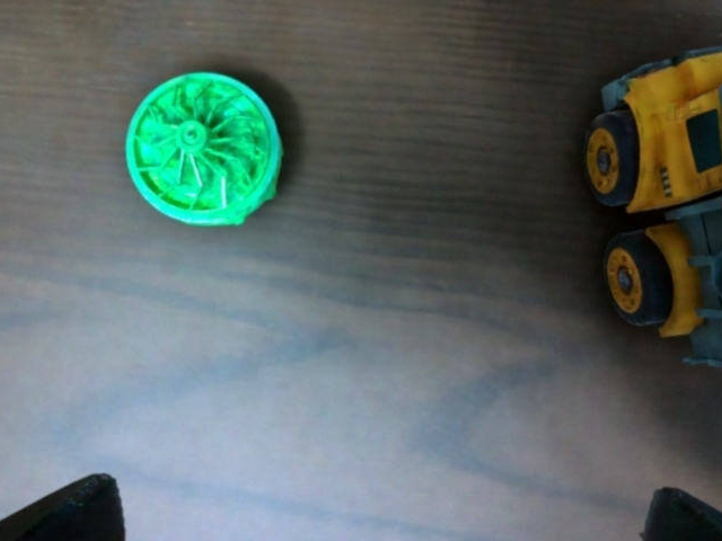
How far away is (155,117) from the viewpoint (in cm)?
17.9

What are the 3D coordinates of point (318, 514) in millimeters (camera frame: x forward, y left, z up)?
(200, 15, -89)

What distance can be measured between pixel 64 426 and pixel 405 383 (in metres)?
0.125

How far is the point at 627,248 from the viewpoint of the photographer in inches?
7.19

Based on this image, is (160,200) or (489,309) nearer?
(160,200)

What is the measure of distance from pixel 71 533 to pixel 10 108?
7.30 inches

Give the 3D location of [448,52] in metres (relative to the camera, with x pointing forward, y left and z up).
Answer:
(0.210, -0.033, 0.083)

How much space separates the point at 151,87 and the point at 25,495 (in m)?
0.157

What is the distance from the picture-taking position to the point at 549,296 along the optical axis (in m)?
0.205

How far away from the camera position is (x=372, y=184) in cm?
20.6

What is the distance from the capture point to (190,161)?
0.183 m

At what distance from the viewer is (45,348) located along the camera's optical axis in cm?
20.1

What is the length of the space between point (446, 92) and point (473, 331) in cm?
9.0

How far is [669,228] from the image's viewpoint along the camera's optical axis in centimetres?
17.5

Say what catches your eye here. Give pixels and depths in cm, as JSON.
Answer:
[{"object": "green round toy", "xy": [194, 127], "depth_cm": 17.2}]

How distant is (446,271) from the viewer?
0.673 ft

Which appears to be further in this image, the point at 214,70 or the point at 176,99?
the point at 214,70
